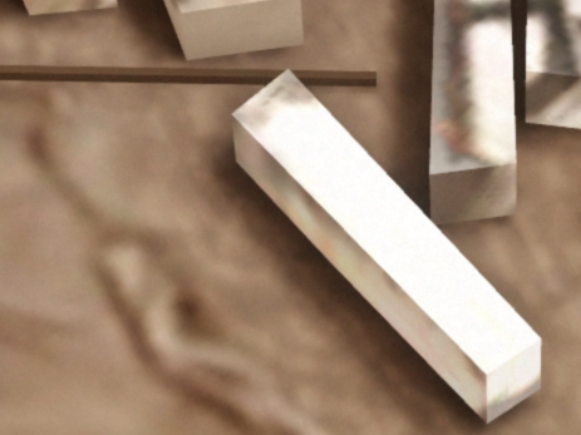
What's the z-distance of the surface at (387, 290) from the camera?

~51.1 centimetres

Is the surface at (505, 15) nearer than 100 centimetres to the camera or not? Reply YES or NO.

YES

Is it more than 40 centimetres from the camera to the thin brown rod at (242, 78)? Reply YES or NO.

YES

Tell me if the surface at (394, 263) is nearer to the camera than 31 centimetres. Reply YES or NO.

NO

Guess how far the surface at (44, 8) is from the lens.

~55.5 centimetres

